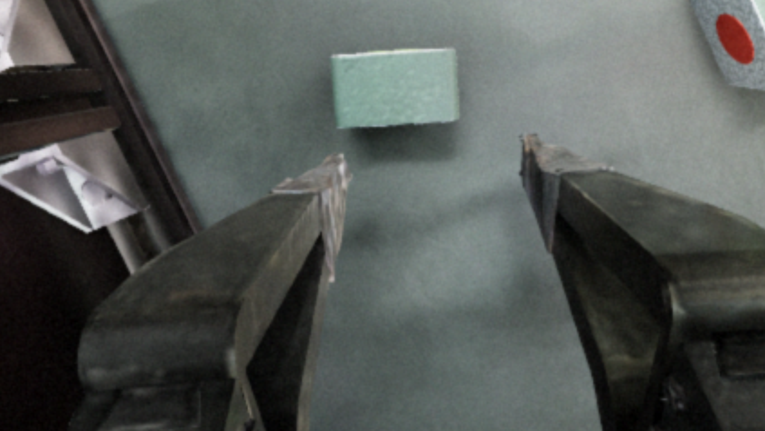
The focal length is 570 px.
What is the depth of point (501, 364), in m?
0.221
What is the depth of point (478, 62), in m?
0.203
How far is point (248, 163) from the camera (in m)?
0.204
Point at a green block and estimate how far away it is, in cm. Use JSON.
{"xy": [411, 80], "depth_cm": 16.6}
